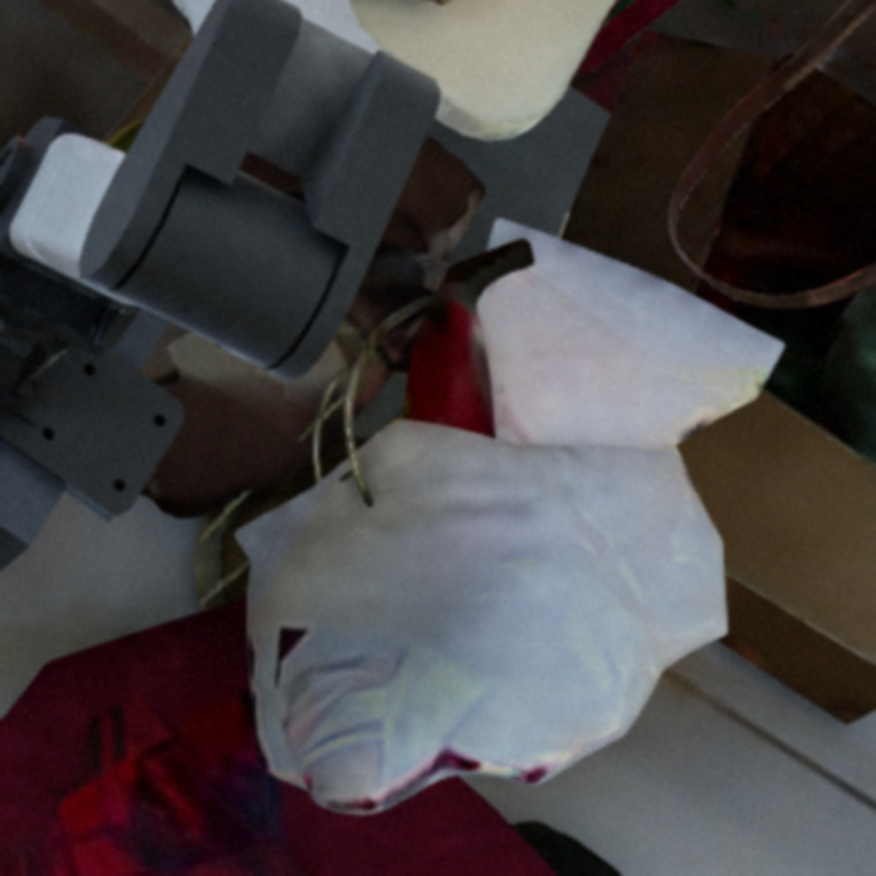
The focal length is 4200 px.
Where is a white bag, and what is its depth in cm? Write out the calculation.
Pixel: (578, 568)
Opposite edges: (310, 794), (706, 302)
Size in the image = √((706 - 310)² + (794 - 302)²) = 632 px
True size ≈ 38.7 cm
Distance = focal length × true size / size in the image = 4200 × 38.7 / 632 = 257.2 cm
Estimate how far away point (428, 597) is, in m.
2.392
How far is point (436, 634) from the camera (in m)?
2.376
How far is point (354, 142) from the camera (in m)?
1.563
